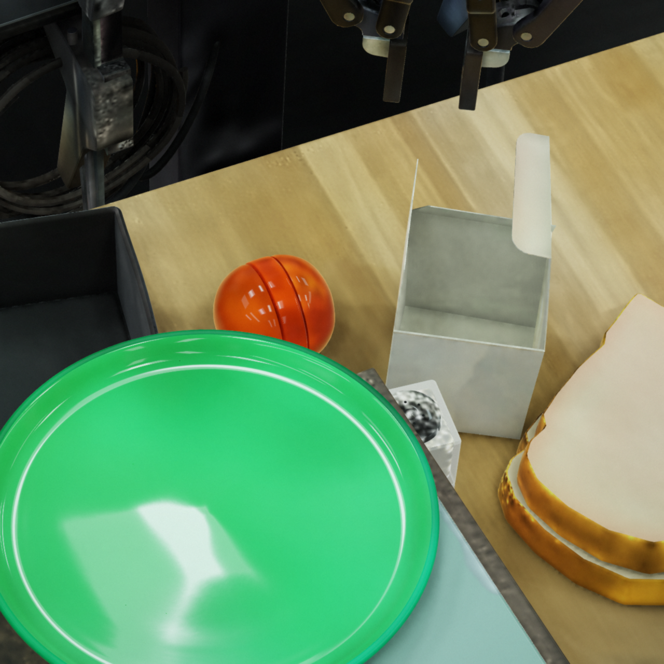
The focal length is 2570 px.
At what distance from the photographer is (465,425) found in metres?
1.247

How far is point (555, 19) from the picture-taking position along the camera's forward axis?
3.592ft

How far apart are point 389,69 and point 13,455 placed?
252mm

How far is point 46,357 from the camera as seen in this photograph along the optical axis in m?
1.261

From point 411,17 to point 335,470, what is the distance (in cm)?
148.8

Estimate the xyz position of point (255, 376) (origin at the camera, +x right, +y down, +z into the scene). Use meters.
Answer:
(-0.031, 0.018, 1.043)

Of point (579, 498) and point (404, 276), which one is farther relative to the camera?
point (404, 276)

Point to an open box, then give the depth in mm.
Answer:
(484, 269), 1267 mm

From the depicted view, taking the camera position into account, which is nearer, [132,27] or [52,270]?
[52,270]

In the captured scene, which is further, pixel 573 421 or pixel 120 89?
pixel 120 89

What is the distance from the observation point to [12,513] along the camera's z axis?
996 millimetres

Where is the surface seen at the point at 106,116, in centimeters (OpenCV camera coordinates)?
(-12.8, -12.2, 145.3)

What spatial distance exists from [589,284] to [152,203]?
0.753 feet

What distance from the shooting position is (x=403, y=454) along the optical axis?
1.018 metres

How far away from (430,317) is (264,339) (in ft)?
0.858

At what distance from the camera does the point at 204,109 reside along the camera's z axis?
164.1 cm

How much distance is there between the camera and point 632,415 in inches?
47.79

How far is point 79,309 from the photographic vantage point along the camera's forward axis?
4.201 feet
